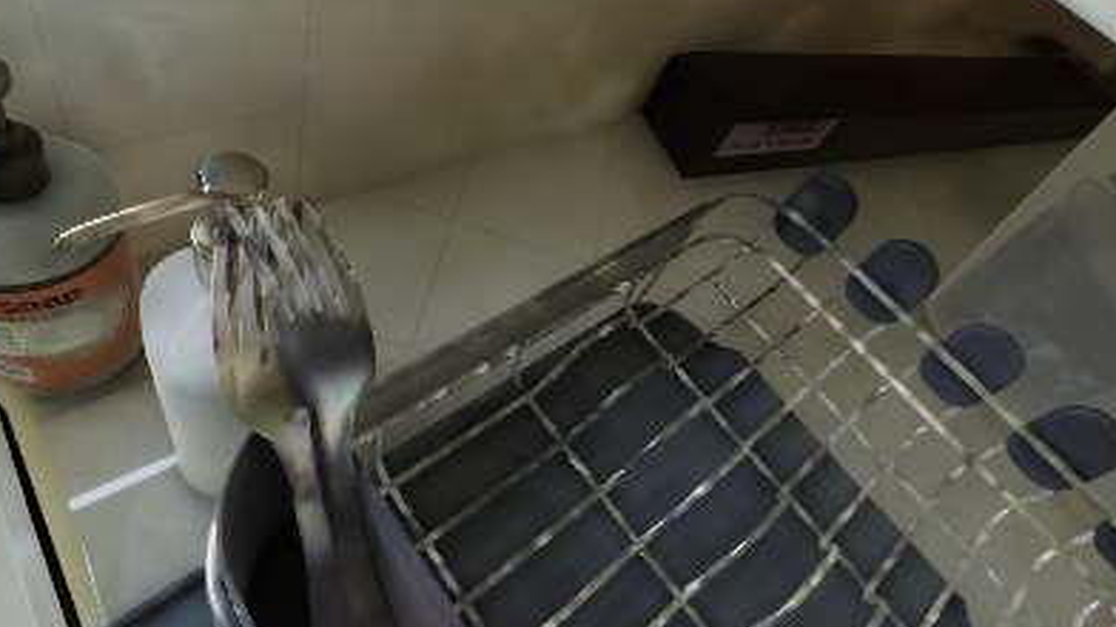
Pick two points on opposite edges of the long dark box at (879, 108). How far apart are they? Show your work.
True size ≈ 11.0 cm
Edge pixels: (874, 54), (884, 159)
Size in pixels = sqrt((884 - 874)^2 + (159 - 54)^2) = 105 px
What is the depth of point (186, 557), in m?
0.33
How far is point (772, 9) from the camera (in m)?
0.65
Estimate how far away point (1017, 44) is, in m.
1.02
